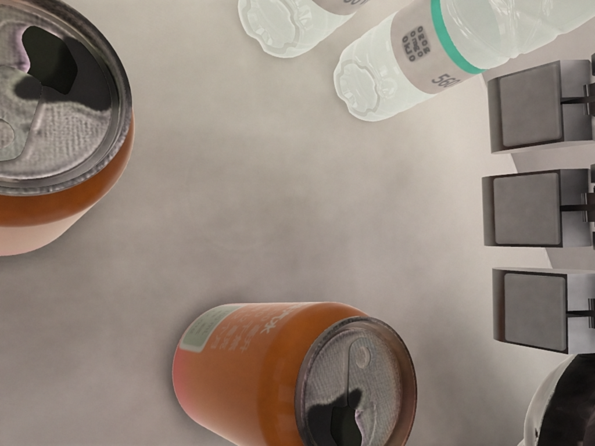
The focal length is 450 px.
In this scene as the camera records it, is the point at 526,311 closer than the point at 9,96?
No

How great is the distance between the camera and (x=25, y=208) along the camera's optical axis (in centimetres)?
11.5

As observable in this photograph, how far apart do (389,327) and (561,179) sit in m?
0.082

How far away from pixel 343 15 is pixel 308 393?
0.693 feet

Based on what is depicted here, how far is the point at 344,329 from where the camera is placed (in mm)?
163

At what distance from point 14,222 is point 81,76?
0.141 feet

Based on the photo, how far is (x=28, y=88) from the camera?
0.113m

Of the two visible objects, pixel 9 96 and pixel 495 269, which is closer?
pixel 9 96

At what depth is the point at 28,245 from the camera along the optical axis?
0.551 feet

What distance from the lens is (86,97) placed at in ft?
0.402

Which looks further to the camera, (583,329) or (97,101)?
(583,329)

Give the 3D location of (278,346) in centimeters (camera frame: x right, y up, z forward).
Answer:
(-0.7, -4.4, 15.7)

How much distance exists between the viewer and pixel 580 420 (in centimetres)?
18.8

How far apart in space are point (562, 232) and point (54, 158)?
0.167m

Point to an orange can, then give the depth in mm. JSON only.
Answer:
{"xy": [319, 396], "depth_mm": 151}

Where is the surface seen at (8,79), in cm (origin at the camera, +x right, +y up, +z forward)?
(-7.2, 3.6, 11.1)

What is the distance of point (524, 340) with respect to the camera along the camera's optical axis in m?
0.167

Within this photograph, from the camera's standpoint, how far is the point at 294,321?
16.4 cm
